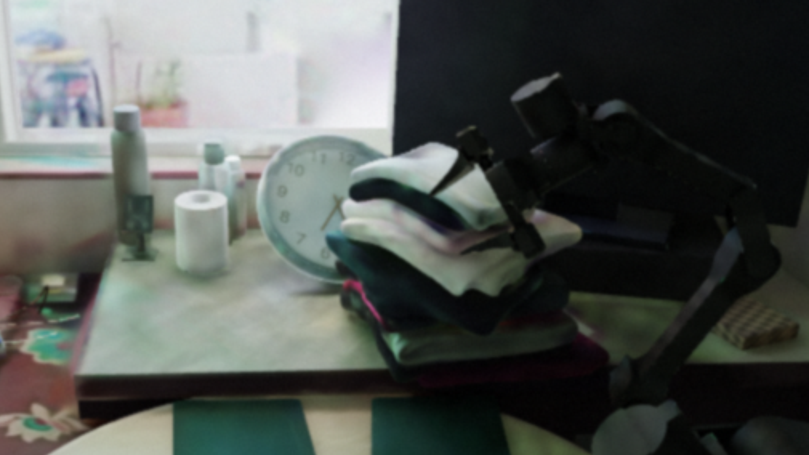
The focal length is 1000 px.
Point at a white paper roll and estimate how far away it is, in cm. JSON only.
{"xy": [199, 247], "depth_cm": 188.4}
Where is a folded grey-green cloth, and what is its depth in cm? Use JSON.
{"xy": [444, 338], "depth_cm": 152.7}
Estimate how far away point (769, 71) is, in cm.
169.0
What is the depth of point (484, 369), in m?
1.558
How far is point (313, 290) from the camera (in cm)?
185.2
